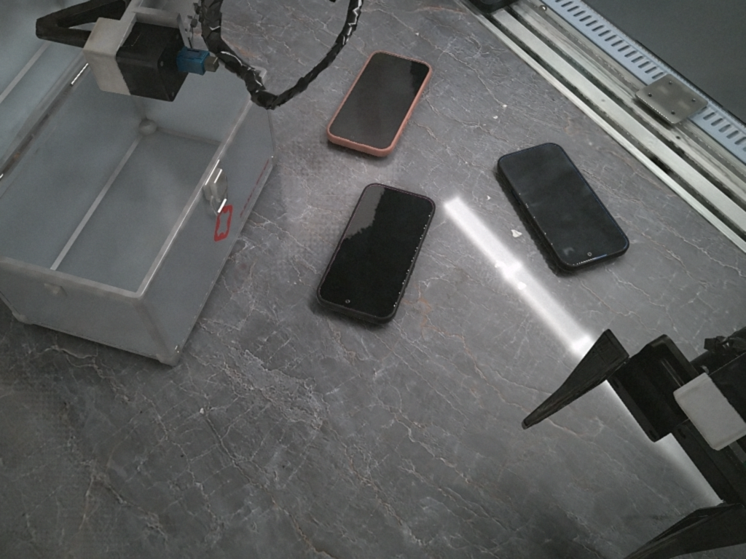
Could you tell me the width of the phone at [374, 249], in mm? Answer in a sentence.
Answer: To grasp the phone at [374, 249], the gripper must open about 70 mm.
Measure the black rounded rectangle at [342, 310] to the phone at [374, 249], straight line. Use mm. Answer in a sentence.
Answer: The direct distance between the black rounded rectangle at [342, 310] and the phone at [374, 249] works out to 72 mm.
What depth does the camera see the phone at [374, 249] at, in mm? Answer in a sentence.
Answer: Seen from the camera, the phone at [374, 249] lies at a depth of 646 mm.
